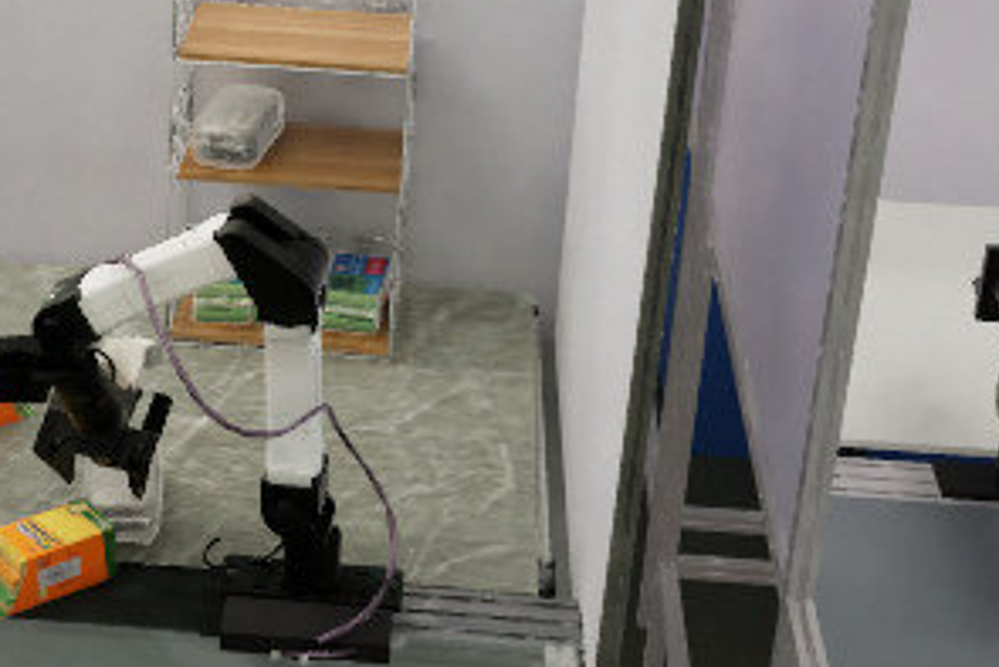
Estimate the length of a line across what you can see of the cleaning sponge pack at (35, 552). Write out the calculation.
Physical size: about 9.5 cm
Endpoints: (23, 518), (53, 599)
Size in pixels = sqrt((53 - 23)^2 + (599 - 518)^2) = 86 px
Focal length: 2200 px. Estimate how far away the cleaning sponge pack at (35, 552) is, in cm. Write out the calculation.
Depth = focal length * physical size / size in pixels = 2200 * 9.5 / 86 = 243.0 cm
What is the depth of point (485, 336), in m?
2.969
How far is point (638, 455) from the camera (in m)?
1.974
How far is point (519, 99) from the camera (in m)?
2.964
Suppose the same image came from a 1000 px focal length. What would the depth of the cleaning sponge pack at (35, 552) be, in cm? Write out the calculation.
Depth = focal length * physical size / size in pixels = 1000 * 9.5 / 86 = 110.5 cm
